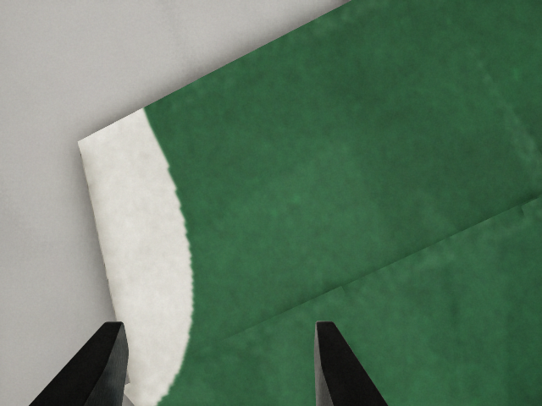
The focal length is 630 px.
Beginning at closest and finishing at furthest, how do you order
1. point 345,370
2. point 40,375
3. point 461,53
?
point 345,370 → point 461,53 → point 40,375

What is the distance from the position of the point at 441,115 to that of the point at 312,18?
1.91 inches

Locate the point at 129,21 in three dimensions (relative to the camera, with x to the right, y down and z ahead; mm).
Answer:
(-43, -56, 194)

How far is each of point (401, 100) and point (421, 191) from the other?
0.087 ft

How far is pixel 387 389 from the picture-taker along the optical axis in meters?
0.183

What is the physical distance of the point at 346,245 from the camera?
183mm

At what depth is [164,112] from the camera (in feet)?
0.616

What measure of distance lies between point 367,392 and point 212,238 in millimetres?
89

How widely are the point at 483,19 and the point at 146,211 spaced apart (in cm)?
11.1

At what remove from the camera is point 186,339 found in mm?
189

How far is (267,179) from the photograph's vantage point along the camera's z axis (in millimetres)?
184

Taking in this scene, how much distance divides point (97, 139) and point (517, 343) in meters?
0.136

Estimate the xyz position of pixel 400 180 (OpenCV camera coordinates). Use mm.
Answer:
(37, -6, 180)

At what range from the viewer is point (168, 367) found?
0.189 metres

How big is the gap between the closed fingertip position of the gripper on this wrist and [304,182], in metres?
0.065

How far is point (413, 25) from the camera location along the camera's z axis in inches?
7.02

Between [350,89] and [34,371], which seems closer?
[350,89]

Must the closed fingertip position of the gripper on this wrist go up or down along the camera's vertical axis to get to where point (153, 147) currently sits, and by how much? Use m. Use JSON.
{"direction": "up", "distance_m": 0.045}

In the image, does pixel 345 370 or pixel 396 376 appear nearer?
pixel 345 370

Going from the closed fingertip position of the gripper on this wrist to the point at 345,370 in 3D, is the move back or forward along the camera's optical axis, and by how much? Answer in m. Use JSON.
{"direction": "back", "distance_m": 0.019}

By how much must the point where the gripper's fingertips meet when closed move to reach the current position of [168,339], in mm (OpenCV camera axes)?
(-20, 13, 58)

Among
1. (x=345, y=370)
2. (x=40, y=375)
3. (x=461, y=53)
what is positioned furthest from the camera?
(x=40, y=375)

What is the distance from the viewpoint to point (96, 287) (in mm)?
205

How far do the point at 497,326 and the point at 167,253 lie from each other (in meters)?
0.098

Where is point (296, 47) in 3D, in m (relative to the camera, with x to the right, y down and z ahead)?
(0.007, -0.045, 0.182)

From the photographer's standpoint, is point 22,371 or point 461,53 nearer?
point 461,53

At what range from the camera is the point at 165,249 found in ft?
0.618
